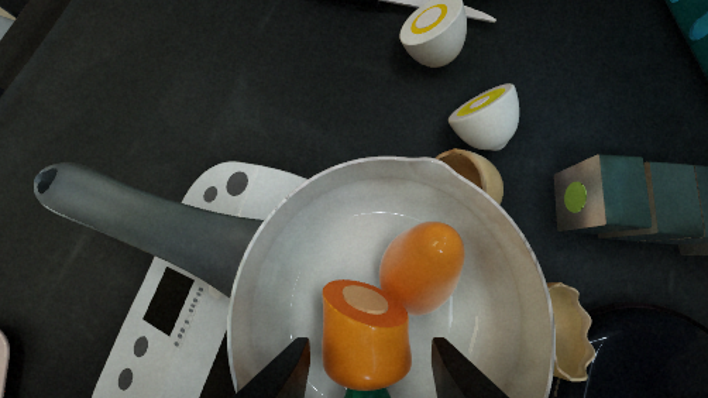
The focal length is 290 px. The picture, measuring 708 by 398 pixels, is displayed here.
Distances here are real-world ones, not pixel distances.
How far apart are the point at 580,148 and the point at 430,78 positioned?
0.348 feet

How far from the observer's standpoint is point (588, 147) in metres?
0.17

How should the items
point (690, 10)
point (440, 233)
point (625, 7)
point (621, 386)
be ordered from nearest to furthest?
1. point (440, 233)
2. point (621, 386)
3. point (690, 10)
4. point (625, 7)

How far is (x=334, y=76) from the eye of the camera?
0.20 metres

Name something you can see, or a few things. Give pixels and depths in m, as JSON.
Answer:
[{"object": "sushi slice", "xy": [676, 218], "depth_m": 0.127}, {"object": "orange toy food", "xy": [370, 332], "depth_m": 0.095}, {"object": "halved boiled egg", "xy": [428, 30], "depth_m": 0.163}]

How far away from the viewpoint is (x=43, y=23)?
0.22 meters

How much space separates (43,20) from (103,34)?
4.8 centimetres

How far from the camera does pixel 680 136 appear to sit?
17.1cm

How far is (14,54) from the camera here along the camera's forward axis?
21.6 cm

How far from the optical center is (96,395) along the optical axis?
0.14 meters

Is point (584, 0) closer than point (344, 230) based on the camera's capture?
No

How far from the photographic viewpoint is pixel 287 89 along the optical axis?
0.20 meters

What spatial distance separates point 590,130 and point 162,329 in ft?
0.88

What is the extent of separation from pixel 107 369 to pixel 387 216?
6.01 inches

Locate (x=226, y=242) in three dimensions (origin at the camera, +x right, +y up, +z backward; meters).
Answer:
(-0.048, -0.017, -0.115)

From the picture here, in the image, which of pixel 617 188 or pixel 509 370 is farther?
pixel 617 188

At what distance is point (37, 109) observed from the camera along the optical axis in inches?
8.04

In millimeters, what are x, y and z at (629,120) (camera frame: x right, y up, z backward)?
(181, 51, -175)
